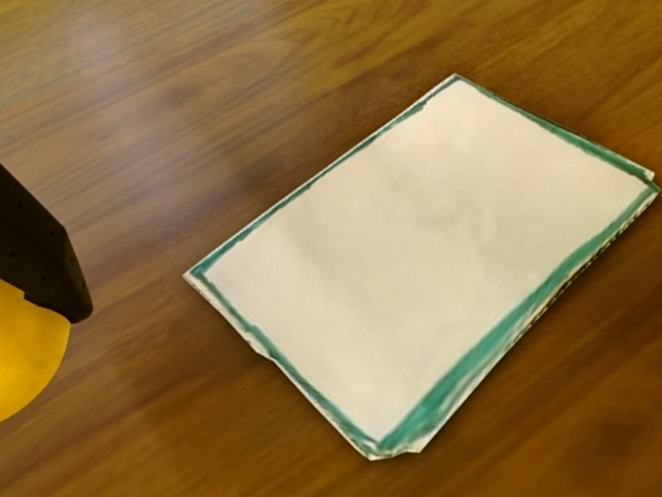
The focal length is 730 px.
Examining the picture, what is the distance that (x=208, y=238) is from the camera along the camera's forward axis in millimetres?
279

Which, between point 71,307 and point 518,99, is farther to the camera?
point 518,99

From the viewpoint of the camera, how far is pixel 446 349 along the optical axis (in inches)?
9.20

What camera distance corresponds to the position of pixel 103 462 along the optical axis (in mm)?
226

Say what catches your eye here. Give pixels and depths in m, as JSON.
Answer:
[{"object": "white paper sheet", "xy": [470, 246], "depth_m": 0.259}]

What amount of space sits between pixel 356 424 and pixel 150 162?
15.1 cm

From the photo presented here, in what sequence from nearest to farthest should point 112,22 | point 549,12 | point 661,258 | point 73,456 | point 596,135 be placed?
point 73,456, point 661,258, point 596,135, point 549,12, point 112,22

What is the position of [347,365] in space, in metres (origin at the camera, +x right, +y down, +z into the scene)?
(0.005, 0.038, 0.234)

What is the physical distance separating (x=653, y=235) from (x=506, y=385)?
0.083 meters

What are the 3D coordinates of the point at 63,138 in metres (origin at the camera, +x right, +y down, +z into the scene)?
(-0.117, -0.048, 0.325)

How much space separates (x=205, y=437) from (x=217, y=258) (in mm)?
69

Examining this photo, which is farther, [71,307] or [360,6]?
[360,6]

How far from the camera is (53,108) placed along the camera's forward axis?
13.36 inches

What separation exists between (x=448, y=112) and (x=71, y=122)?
0.551 ft

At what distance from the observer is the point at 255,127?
12.43 inches

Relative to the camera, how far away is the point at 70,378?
0.809ft

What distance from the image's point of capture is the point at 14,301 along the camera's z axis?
0.563ft

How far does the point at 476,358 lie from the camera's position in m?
0.230
